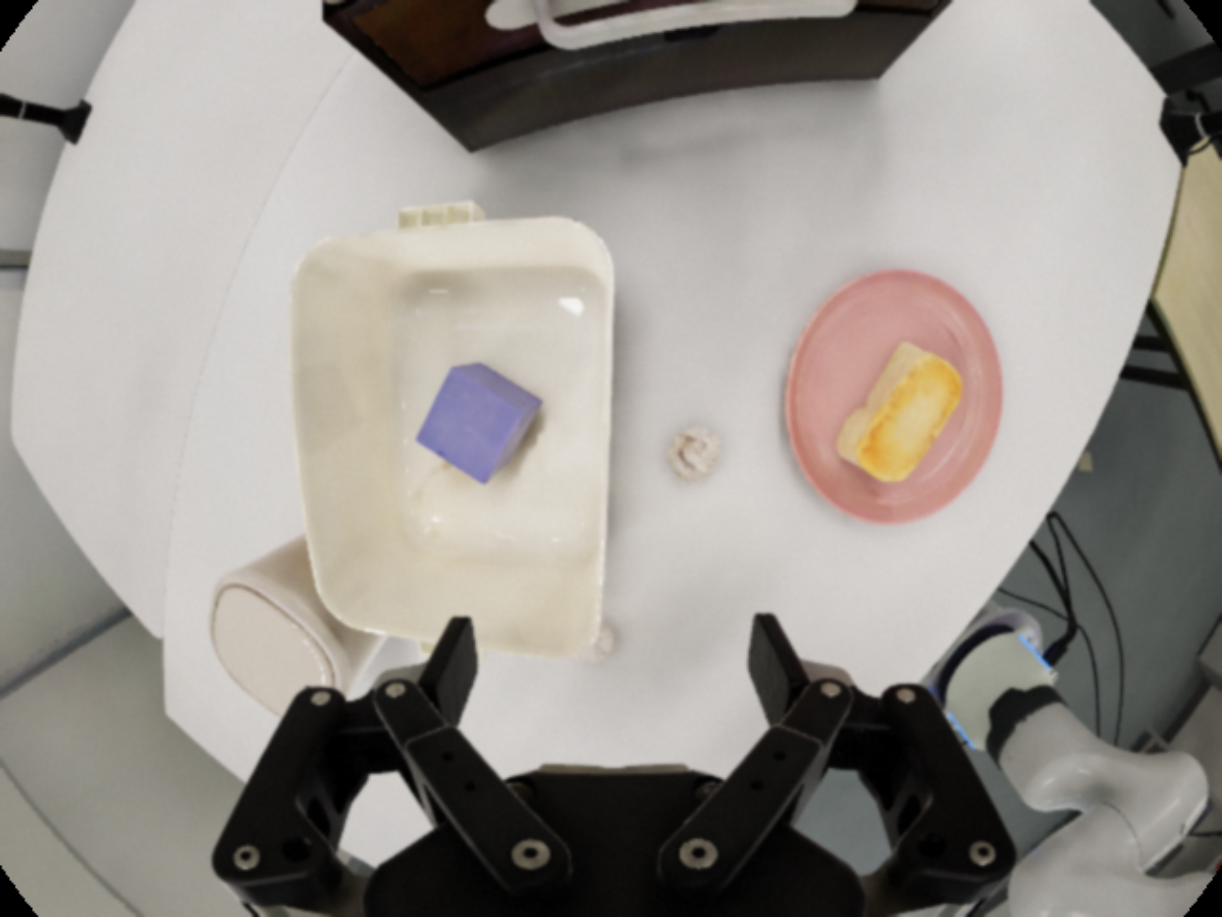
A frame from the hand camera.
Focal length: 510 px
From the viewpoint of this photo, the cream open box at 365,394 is 334 mm away.
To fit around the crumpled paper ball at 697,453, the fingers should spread 36 mm.
